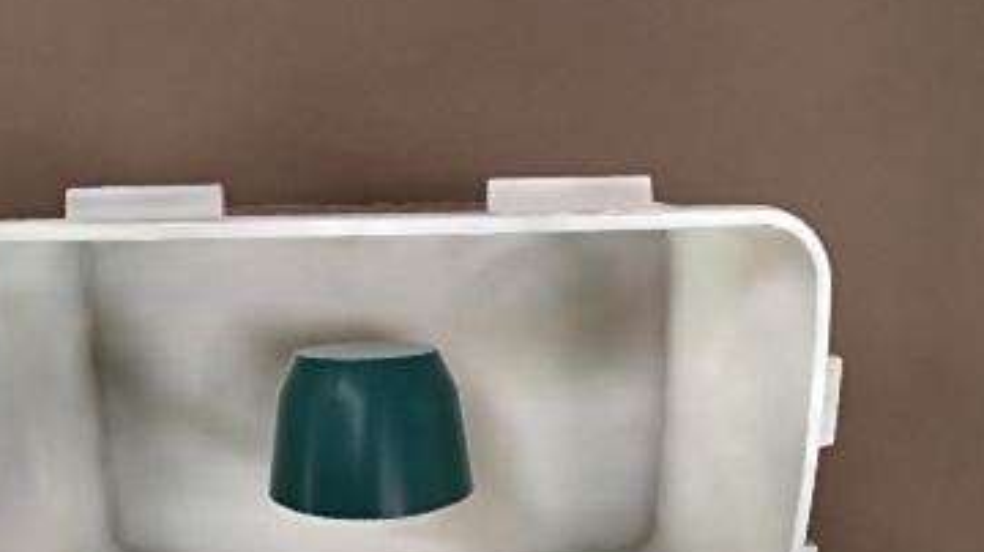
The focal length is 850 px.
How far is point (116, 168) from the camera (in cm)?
28.2
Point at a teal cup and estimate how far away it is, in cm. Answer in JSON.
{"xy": [343, 452], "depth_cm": 22.8}
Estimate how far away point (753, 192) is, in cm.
28.4
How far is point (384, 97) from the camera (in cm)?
28.0
